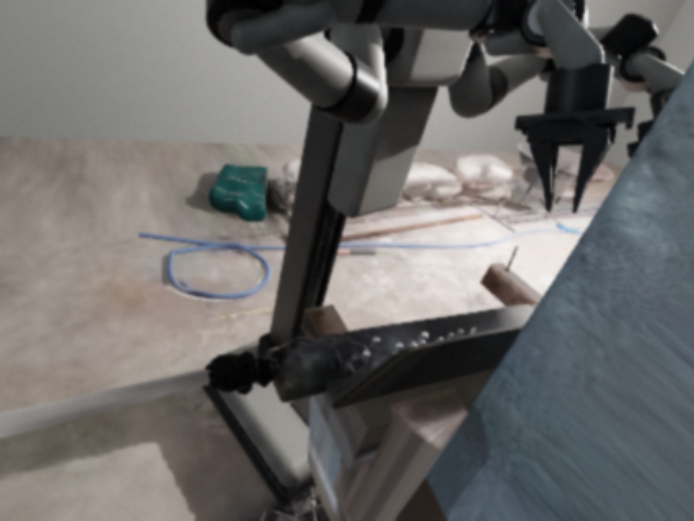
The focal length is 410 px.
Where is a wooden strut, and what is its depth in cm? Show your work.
Pixel: (507, 288)
Edge pixels: (500, 300), (520, 276)
Span in the image = √((520 − 500)² + (300 − 276)²) = 31 px
Real span ≈ 5.3 cm
Distance from the camera = focal length × real span / span in the image = 410 × 5.3 / 31 = 70.1 cm
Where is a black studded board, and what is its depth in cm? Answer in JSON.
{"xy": [421, 350], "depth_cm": 32.7}
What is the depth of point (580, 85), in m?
0.408
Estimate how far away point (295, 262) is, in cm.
112.6
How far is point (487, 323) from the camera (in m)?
0.448
